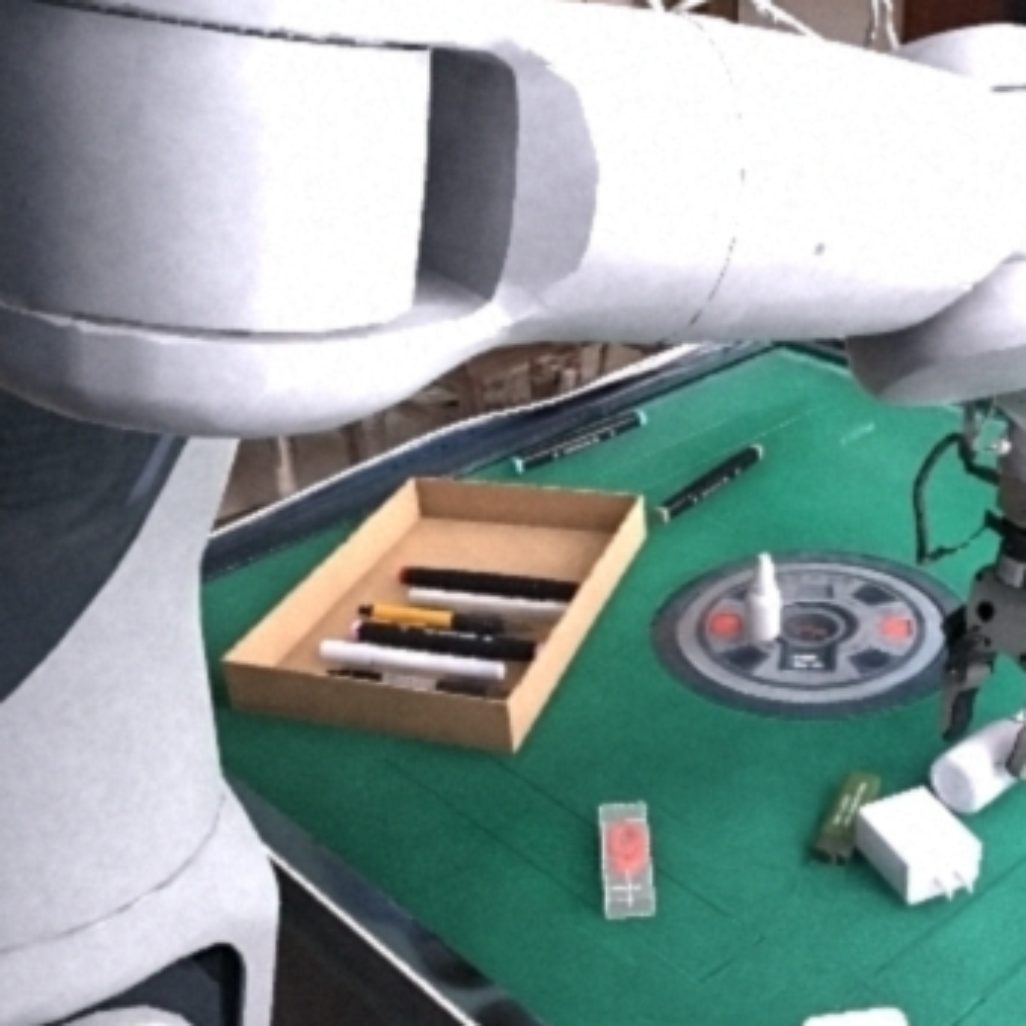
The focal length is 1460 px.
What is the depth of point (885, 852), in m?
0.841
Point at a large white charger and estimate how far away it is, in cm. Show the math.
Pixel: (917, 825)
Opposite edges: (878, 800), (957, 888)
Size in the image = sqrt((957 - 878)**2 + (888 - 800)**2) = 118 px
Real size ~ 6.8 cm
Depth = focal length * real size / size in the image = 1460 * 6.8 / 118 = 84.1 cm
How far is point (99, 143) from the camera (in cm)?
30.8
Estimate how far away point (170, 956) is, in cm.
64.3
